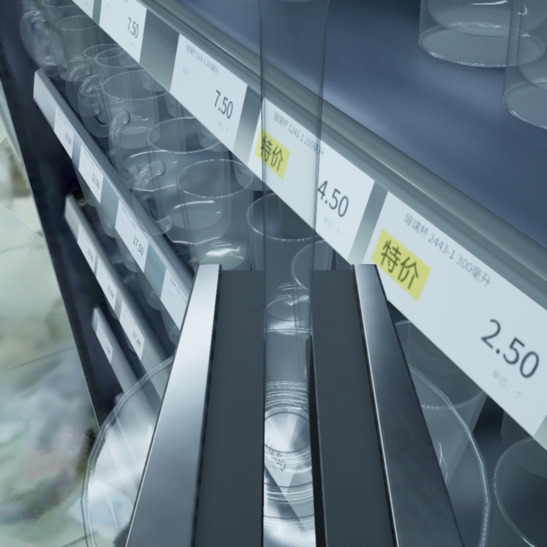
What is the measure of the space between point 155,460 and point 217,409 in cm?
1.2

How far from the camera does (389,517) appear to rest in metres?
0.08

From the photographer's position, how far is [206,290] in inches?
4.29

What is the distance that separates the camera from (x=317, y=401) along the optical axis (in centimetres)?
9.2

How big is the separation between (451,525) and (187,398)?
1.48 inches

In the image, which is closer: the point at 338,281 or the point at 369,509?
the point at 369,509

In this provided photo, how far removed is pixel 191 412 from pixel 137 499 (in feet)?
0.05

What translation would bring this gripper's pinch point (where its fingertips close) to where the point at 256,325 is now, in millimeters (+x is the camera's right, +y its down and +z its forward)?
(-5, 0, -16)

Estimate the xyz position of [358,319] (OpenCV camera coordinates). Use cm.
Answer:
(1.4, 0.7, 10.5)

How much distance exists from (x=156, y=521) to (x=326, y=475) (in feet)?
0.07

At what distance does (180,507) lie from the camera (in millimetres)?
77

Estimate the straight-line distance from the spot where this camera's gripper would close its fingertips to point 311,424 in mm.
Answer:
20

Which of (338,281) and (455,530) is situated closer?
(455,530)

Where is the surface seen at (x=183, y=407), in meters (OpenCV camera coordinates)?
(-0.012, 0.018, 0.089)

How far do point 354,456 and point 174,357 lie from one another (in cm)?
3.0

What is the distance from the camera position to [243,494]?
79 mm

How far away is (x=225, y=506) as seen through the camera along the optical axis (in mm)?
78

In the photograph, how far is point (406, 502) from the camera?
0.08m

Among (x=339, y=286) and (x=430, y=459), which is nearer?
(x=430, y=459)

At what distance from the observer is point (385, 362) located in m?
0.10

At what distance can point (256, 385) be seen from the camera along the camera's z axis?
93 millimetres

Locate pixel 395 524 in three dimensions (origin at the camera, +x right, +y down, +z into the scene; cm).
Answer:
(1.4, 2.9, 7.5)

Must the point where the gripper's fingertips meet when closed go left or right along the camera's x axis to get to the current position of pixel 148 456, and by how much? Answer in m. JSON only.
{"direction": "left", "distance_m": 0.018}
